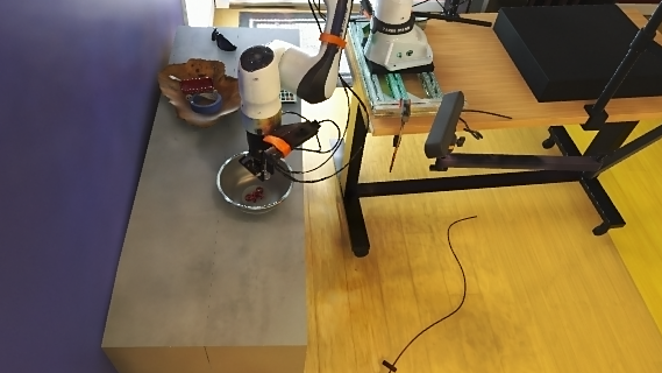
The spot at pixel (184, 219): more than 80 centimetres from the lens or not?
A. Yes
B. No
A
How far from the camera would you say the spot at pixel (146, 115) is?
A. 217 centimetres
B. 144 centimetres
B
From where this photo was taken, how far away is the spot at pixel (84, 202)?
A. 95 centimetres
B. 145 centimetres
C. 62 centimetres
D. 40 centimetres
A
How far is the spot at pixel (184, 219) from the spot at pixel (146, 115)?
A. 38 centimetres
B. 23 centimetres
A
Estimate the distance from the camera to the spot at pixel (552, 50).
A. 166 centimetres
B. 113 centimetres
C. 76 centimetres
D. 245 centimetres
A
Which is farther out, the spot at pixel (78, 110) or the spot at pixel (11, 361)?
A. the spot at pixel (78, 110)
B. the spot at pixel (11, 361)
A
Along the viewing direction, how far away is the spot at pixel (388, 6)?
A. 278 centimetres
B. 146 centimetres
B
